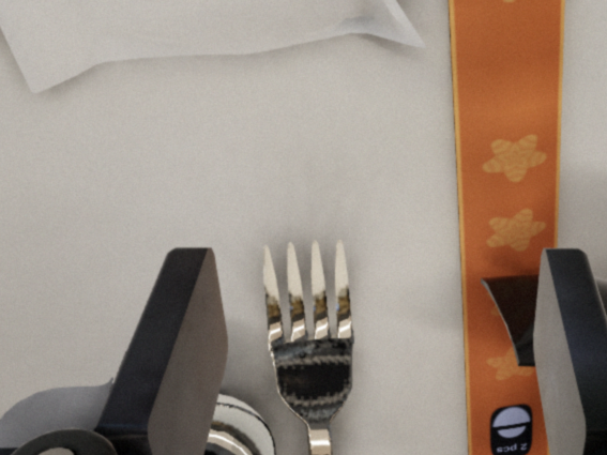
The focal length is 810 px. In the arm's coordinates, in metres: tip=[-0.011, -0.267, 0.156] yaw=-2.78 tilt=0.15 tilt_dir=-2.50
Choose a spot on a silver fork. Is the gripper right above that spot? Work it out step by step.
Silver fork: pixel (320, 393)
Where the gripper would land: (341, 94)
Offset right in the picture ≈ -0.011 m
Offset up in the picture ≈ -0.089 m
Picture right, in the arm's axes = (cos(yaw), sin(yaw)) = (cos(-2.78), sin(-2.78)) = (-0.935, -0.354)
Picture up, in the arm's axes = (-sin(yaw), cos(yaw)) = (0.354, -0.935)
Move = offset right × picture right + offset up × picture up = -0.011 × (-0.935, -0.354) + (-0.089) × (0.354, -0.935) = (-0.021, 0.087) m
New position = tip + move = (-0.011, -0.267) + (-0.021, 0.087) = (-0.032, -0.180) m
Length of the move = √((-0.021)² + 0.087²) = 0.089 m
Lined up (within 0.02 m)? 0.089 ≥ 0.02, so no
